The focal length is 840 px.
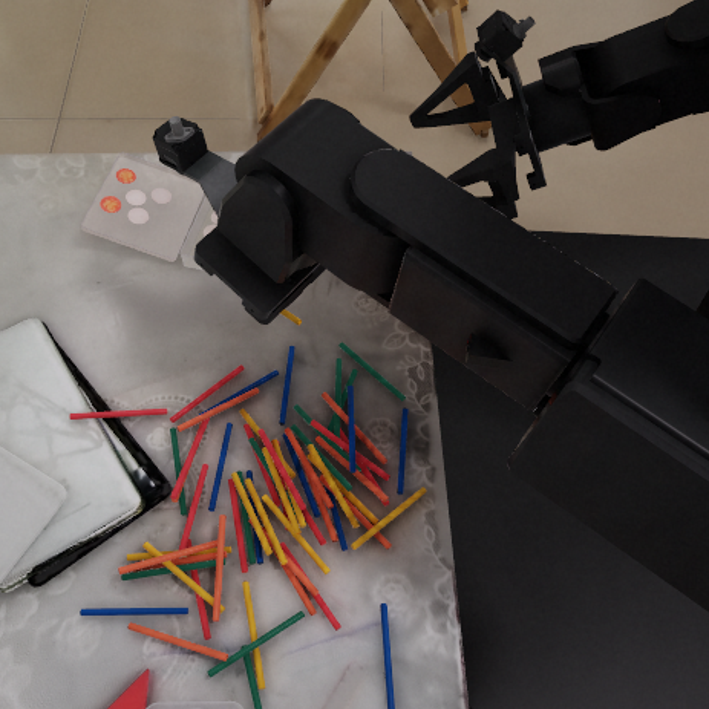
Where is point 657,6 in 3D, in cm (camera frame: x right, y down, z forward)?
(63.1, -72.2, 178.4)

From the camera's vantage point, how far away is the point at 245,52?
5.497 feet

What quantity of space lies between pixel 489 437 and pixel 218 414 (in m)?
0.355

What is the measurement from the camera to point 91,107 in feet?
5.171

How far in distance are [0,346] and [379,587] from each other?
1.212 ft

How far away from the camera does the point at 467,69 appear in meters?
0.739

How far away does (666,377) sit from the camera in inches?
15.66

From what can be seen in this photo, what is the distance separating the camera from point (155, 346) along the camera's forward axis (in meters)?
0.711

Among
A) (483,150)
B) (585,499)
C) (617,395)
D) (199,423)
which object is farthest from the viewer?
(483,150)

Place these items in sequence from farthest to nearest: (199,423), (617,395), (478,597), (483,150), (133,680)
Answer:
(483,150)
(478,597)
(199,423)
(133,680)
(617,395)

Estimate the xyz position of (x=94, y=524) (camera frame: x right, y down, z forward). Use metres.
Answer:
(-0.190, 0.124, 0.607)

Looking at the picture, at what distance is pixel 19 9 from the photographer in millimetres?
1742

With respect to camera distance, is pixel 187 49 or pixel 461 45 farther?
pixel 187 49

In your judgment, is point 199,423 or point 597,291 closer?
point 597,291

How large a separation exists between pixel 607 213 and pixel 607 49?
79.3 cm

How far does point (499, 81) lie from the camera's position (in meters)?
1.639

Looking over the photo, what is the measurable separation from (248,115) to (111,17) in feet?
1.381

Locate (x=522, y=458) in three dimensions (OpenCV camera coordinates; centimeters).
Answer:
(8.6, 5.4, 43.1)

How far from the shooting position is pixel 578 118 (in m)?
0.689

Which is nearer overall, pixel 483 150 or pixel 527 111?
pixel 527 111

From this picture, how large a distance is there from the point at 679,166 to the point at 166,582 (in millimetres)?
1267

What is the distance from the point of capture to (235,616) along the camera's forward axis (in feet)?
1.914

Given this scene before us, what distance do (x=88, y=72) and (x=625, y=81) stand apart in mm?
1258
